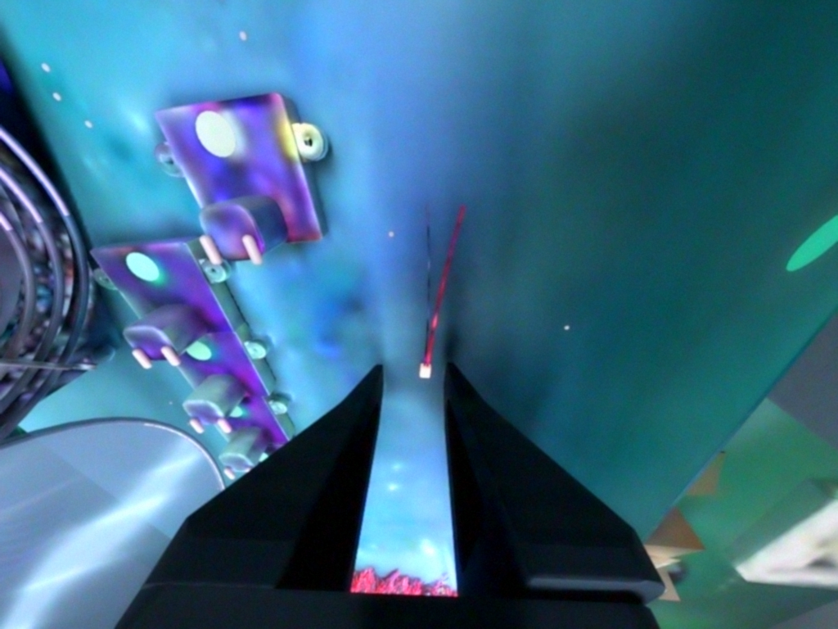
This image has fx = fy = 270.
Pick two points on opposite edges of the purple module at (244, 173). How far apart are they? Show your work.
Physical size ≈ 4.1 cm
Edge pixels: (233, 98), (258, 264)
Size in pixels = sqrt((258 - 233)^2 + (264 - 98)^2) = 168 px
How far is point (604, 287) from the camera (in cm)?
9.8
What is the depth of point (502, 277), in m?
0.097
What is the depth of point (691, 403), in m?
0.127
